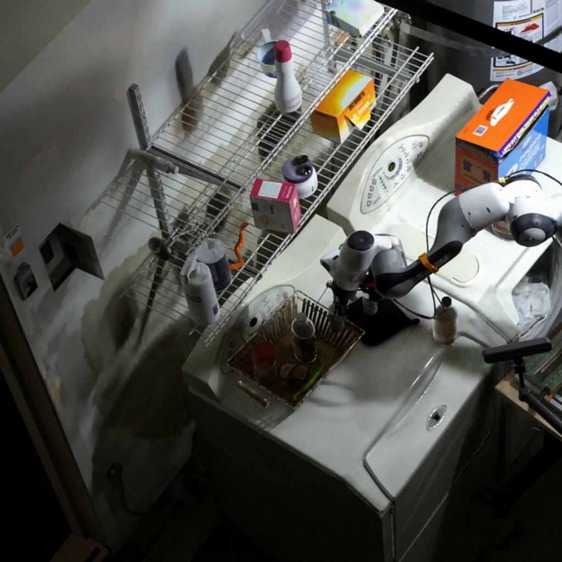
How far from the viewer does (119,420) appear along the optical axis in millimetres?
4637

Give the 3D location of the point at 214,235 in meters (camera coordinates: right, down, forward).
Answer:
(-0.204, -0.139, 4.665)

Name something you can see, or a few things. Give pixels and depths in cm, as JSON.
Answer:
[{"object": "white spray bottle", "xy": [202, 304], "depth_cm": 407.7}, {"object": "brown basket", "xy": [261, 400], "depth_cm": 421.5}, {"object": "white appliance", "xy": [400, 464], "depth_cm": 427.7}]

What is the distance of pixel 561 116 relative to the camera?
5550 millimetres

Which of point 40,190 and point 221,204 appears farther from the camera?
point 221,204

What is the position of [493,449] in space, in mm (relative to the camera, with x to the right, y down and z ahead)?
(691, 546, 4944)

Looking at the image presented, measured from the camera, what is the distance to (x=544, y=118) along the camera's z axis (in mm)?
4619

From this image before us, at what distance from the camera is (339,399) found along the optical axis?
4.355m

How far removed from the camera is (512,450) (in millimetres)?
5102

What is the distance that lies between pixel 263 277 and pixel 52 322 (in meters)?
0.704

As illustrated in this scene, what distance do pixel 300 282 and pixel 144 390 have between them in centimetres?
60.8

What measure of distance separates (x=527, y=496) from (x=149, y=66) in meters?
2.107

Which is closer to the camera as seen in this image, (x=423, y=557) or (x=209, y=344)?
(x=209, y=344)

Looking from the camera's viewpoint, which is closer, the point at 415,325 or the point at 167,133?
the point at 167,133

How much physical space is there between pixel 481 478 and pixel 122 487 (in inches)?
46.09

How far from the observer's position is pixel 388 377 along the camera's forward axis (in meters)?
4.382

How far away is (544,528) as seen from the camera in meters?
5.054

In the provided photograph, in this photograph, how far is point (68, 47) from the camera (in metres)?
3.593
